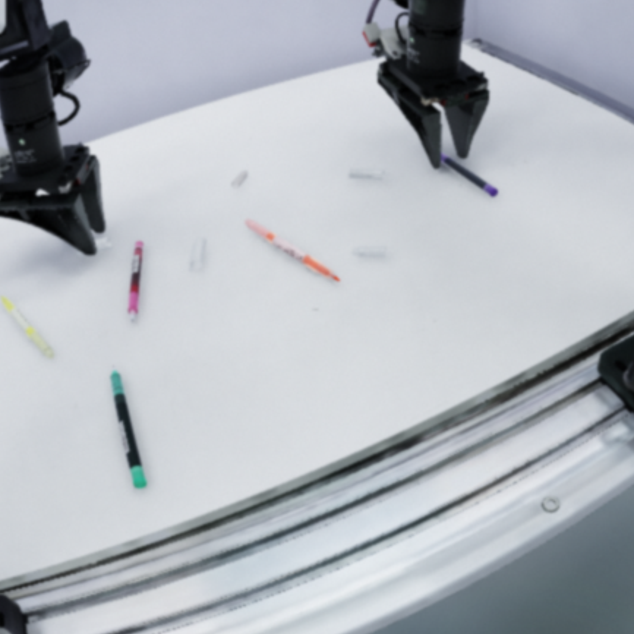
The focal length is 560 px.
Is the surface at x=211, y=526 less than 50 cm out from the lens? Return a boolean. true
Next, the distance between the surface at x=429, y=299 and the surface at x=136, y=486. 27.0 cm
From the camera's point of view, is the surface at x=429, y=299 or the surface at x=407, y=136 farther away? the surface at x=407, y=136
